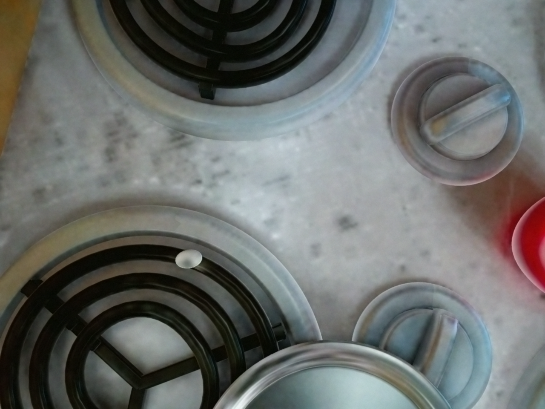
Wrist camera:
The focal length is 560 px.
The distance from the camera to the stove knob seen at (451, 108) is 0.214 m.
The z-distance from the camera to the point at (19, 187) is 0.224 m.
From where the picture was taken, the point at (494, 297) is about 0.224 m away.
The actual distance between the stove knob seen at (451, 108) and the point at (494, 297) is close to 0.076 m.
